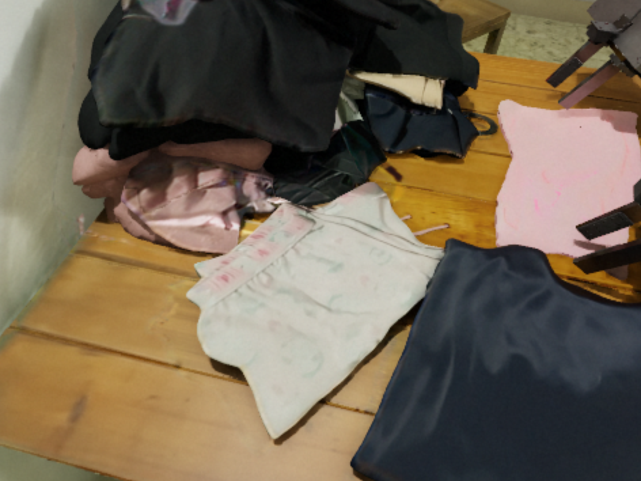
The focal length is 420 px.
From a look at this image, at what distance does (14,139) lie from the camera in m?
0.416

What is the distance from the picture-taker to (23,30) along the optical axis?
1.293 feet

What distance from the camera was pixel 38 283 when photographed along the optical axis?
49.0cm

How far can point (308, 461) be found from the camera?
0.379 m

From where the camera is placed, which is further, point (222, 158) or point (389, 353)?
point (222, 158)

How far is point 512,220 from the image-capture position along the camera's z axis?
518mm

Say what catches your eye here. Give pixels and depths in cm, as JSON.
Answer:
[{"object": "folded white patterned shorts", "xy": [300, 279], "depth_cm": 44.8}, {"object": "folded navy garment", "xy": [565, 385], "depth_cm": 35.7}, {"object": "black sweater", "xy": [213, 19], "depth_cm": 40.3}, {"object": "folded beige garment", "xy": [414, 88], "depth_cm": 55.8}]

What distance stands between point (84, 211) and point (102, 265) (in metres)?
0.085

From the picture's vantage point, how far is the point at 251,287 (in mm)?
430

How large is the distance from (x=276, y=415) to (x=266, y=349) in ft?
0.184

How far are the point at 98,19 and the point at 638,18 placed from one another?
0.693 meters

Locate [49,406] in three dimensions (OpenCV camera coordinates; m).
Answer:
(-0.246, 0.150, 0.410)

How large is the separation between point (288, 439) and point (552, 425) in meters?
0.223

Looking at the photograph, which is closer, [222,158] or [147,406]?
[147,406]

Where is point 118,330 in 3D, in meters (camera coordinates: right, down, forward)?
(-0.206, 0.091, 0.452)

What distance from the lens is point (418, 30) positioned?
1.940 feet

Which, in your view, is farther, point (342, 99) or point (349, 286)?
point (342, 99)

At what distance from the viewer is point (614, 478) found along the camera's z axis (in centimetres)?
32.5
